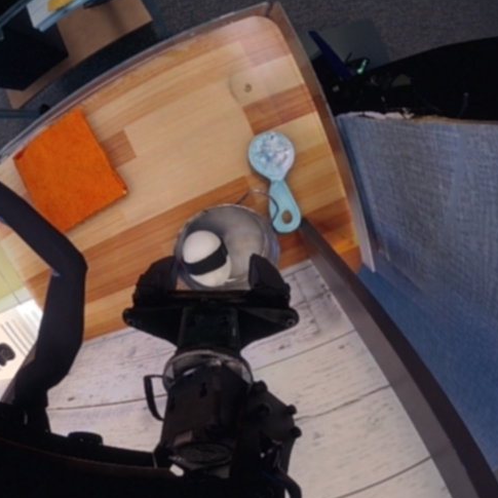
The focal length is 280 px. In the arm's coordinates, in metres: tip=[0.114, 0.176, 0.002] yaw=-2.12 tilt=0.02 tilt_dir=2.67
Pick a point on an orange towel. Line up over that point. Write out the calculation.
Orange towel: at (66, 180)
Spot straight below the gripper: (212, 249)
Error right in the image ≈ -0.144 m
Error up in the image ≈ 0.062 m
Image right, in the arm's axes = (cos(yaw), sin(yaw)) = (cos(-2.12), sin(-2.12)) = (-0.522, -0.853)
Image up, in the arm's axes = (-sin(yaw), cos(yaw)) = (0.853, -0.522)
Move = error right × image right + error up × image up = -0.144 × (-0.522, -0.853) + 0.062 × (0.853, -0.522) = (0.128, 0.090) m
Goal = tip + move = (0.114, 0.176) + (0.128, 0.090) = (0.242, 0.266) m
Length of the move = √(0.128² + 0.090²) = 0.156 m
Already lined up (within 0.02 m)? 0.156 ≥ 0.02, so no
